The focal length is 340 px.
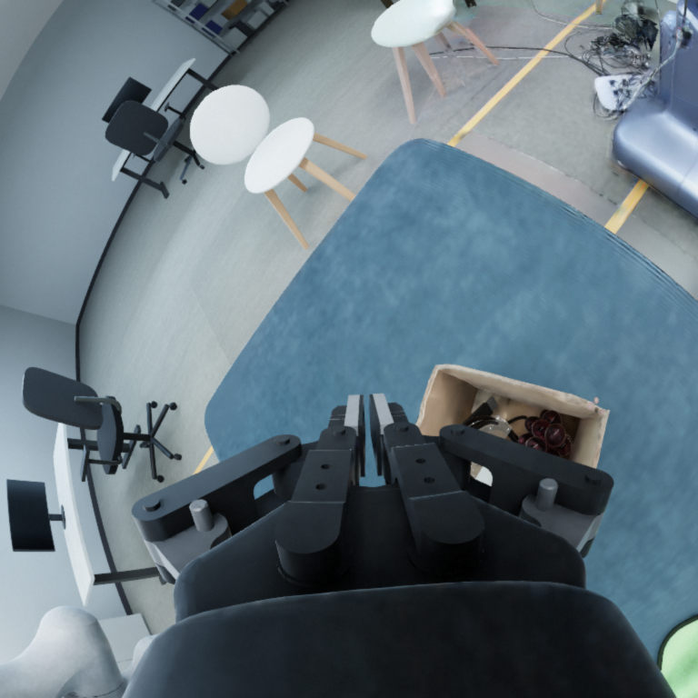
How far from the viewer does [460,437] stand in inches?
4.00

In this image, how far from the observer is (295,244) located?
1.766 meters

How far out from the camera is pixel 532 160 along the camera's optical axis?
3.584 ft

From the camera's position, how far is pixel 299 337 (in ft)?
1.830

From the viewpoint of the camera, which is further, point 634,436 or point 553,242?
point 553,242

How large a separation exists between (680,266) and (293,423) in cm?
126.5

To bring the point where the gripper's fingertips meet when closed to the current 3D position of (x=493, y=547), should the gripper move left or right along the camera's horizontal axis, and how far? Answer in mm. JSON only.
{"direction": "right", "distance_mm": 20}

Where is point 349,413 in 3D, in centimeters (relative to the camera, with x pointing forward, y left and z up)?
(13.2, 0.0, -2.5)

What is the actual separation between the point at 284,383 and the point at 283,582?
515 mm

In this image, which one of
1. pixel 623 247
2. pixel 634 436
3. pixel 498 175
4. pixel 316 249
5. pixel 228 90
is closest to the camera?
pixel 634 436

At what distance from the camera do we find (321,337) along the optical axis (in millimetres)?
531

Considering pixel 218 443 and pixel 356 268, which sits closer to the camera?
pixel 356 268

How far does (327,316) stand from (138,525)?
476 millimetres

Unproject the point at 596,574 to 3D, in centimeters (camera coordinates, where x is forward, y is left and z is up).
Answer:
(24.5, -27.2, -24.8)

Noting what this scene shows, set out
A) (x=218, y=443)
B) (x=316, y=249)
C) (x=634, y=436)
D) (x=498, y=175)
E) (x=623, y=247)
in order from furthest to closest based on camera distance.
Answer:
(x=218, y=443) > (x=316, y=249) > (x=498, y=175) > (x=623, y=247) > (x=634, y=436)

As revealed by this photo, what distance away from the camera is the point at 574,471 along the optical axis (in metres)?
0.073

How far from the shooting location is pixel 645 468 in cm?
24.6

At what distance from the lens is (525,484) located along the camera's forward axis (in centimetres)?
7.9

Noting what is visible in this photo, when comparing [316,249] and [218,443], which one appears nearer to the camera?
[316,249]

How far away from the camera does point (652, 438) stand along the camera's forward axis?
0.249m

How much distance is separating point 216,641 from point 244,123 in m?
1.688

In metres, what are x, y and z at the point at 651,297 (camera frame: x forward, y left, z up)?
(0.272, -0.338, 0.057)

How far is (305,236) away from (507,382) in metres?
1.671

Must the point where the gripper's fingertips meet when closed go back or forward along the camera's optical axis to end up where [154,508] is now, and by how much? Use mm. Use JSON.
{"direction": "back", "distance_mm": 82}

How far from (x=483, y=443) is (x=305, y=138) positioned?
141.7cm

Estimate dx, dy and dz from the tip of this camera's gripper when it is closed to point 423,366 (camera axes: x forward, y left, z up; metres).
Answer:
(0.274, -0.086, 0.009)

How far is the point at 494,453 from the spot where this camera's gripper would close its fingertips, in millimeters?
71
